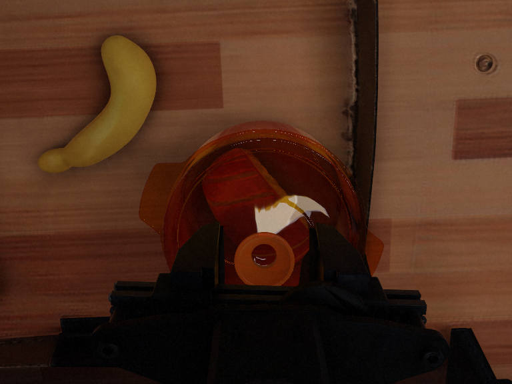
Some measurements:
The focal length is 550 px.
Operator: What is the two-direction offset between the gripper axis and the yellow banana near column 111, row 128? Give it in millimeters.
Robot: left: 67mm, up: 40mm
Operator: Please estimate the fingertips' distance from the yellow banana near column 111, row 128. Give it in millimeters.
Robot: 85mm
